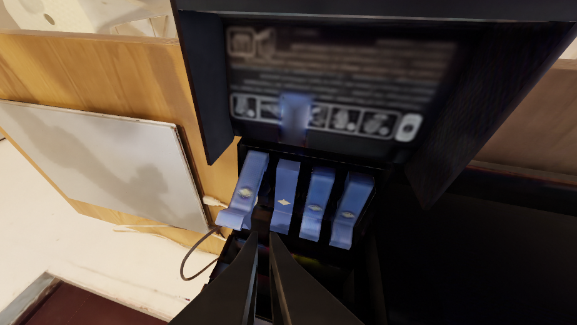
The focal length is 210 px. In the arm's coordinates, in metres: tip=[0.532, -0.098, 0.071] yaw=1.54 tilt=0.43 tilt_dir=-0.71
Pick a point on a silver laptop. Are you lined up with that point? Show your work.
Silver laptop: at (102, 168)
Going straight down, the gripper lands at: (274, 207)
Gap right in the picture ≈ -0.326 m
Gap up in the picture ≈ -0.141 m (as if seen from straight overhead; perspective puts the point's pixel above the landing spot)
Picture right, in the arm's axes = (cos(yaw), sin(yaw)) = (cos(1.54), sin(1.54)) = (0.031, 1.000)
Picture up, in the arm's axes = (-sin(yaw), cos(yaw)) = (-1.000, 0.031)
Move = gap right × picture right + gap up × picture up = -0.326 × (0.031, 1.000) + (-0.141) × (-1.000, 0.031) = (0.131, -0.330) m
Goal = tip + move = (0.532, -0.098) + (0.131, -0.330) = (0.663, -0.428) m
Distance to move = √(0.131² + (-0.330)²) = 0.355 m
Lined up (within 0.02 m)? 0.355 ≥ 0.02, so no
